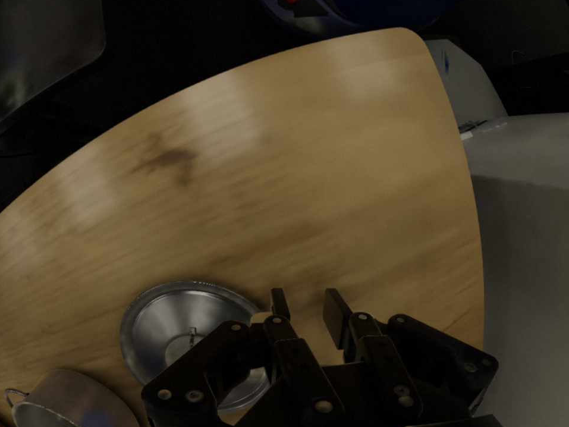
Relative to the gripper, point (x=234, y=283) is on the left.
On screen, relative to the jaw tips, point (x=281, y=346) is lower.
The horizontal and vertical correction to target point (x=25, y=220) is 21 centimetres left and 6 centimetres up.
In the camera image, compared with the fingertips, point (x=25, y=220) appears higher.
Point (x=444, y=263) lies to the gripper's right.
